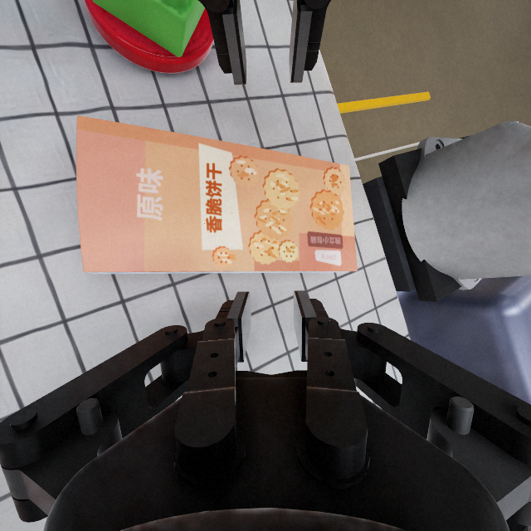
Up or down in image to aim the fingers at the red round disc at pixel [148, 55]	up
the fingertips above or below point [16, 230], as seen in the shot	below
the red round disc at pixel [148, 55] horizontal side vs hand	left
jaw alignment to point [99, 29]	left by 5.0 in / up by 7.1 in
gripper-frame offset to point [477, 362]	right by 12.5 in / down by 7.4 in / forward by 9.2 in
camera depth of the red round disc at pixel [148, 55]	8.1 in
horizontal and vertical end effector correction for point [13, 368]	left by 6.7 in / down by 1.9 in
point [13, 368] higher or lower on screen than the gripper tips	lower
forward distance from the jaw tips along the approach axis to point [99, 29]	3.8 in
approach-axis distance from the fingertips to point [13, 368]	0.5 in
